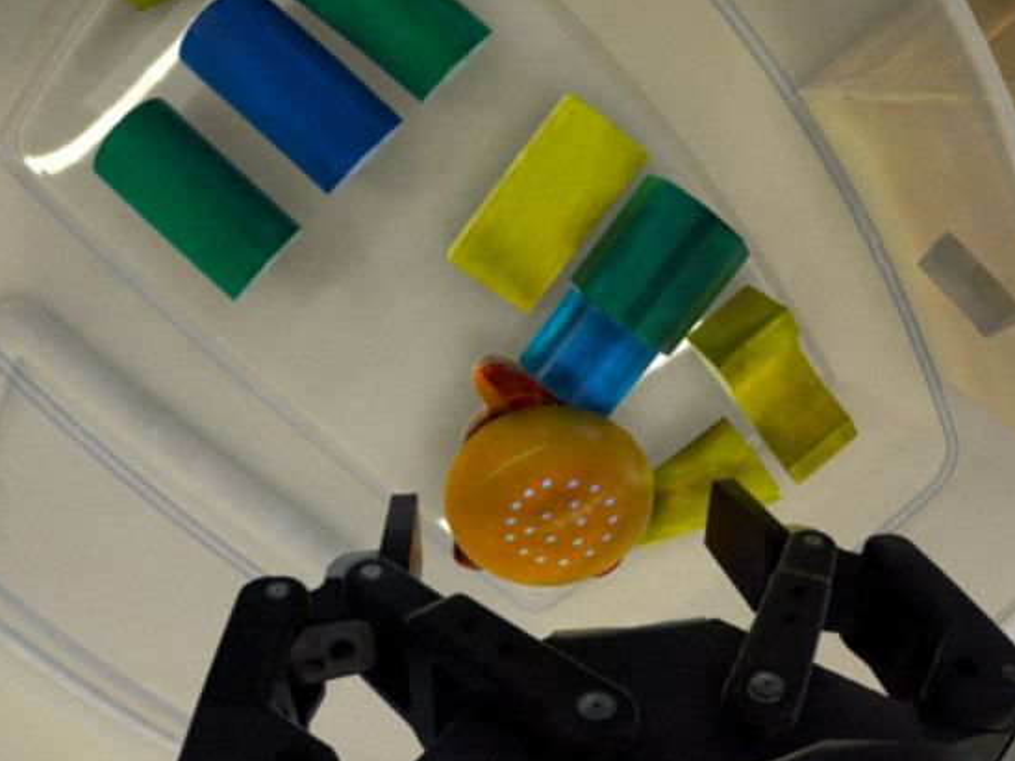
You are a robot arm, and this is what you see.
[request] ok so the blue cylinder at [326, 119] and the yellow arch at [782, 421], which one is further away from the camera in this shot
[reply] the yellow arch
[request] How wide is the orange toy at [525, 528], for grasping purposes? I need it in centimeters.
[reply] 6.9 cm
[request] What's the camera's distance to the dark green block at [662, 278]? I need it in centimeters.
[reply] 14.9 cm
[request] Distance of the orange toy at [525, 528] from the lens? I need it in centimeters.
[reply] 18.9 cm
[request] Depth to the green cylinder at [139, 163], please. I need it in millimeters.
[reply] 132 mm
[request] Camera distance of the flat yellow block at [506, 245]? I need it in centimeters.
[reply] 16.3 cm
